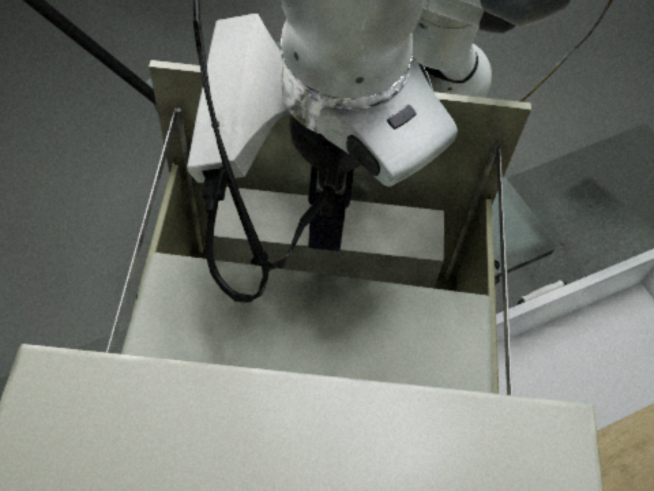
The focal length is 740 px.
<question>the spot at pixel (181, 300) vs the spot at pixel (552, 345), which is further away</question>
<answer>spot at pixel (552, 345)</answer>
<question>Tell me the distance between the camera and the spot at pixel (126, 328). (Unit: metres)</question>
<answer>2.32</answer>
<question>From this vantage point, how far off is the spot at pixel (615, 464)? (Unit: metres)</question>
<answer>1.26</answer>
<question>farther from camera: the spot at pixel (555, 433) than the spot at pixel (424, 265)? (Y/N)</question>
<answer>N</answer>
<question>Camera-to-spot at pixel (649, 307) range? (Unit: metres)</question>
<answer>1.60</answer>
<question>What is the distance between the spot at pixel (649, 307) and the spot at pixel (424, 265), measured point to point? (Unit: metres)</question>
<answer>1.06</answer>
<question>Please compute the straight-line distance between the spot at pixel (555, 433) and the spot at pixel (615, 464). (Unit: metres)</question>
<answer>0.89</answer>
